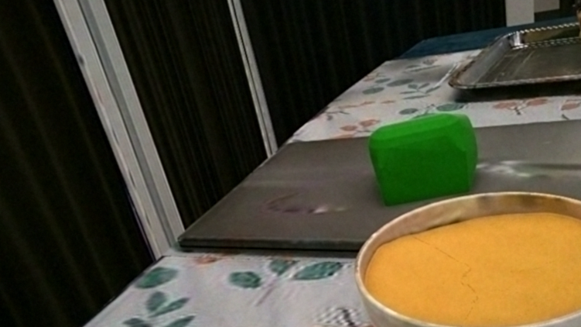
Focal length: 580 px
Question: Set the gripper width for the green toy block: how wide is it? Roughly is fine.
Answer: approximately 8 cm

